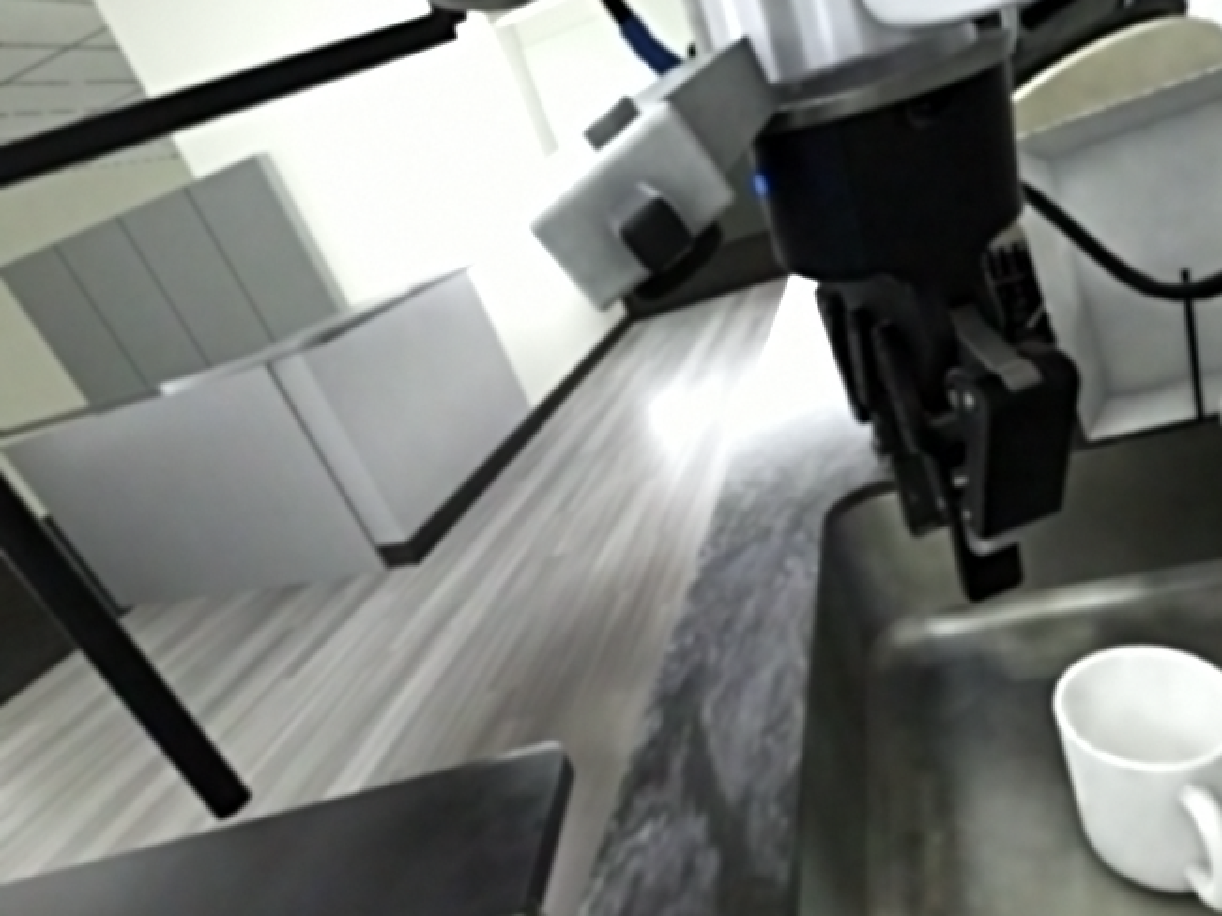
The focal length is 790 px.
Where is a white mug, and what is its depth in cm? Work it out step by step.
Position in the image: (1162, 819)
Endpoints: (1151, 648), (1151, 887)
Apparent size = 887 - 648 = 239 px
Real size ≈ 11.4 cm
Distance = focal length × real size / apparent size = 790 × 11.4 / 239 = 37.7 cm
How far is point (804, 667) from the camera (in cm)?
39.8
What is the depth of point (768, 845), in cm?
31.0
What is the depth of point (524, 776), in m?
0.537
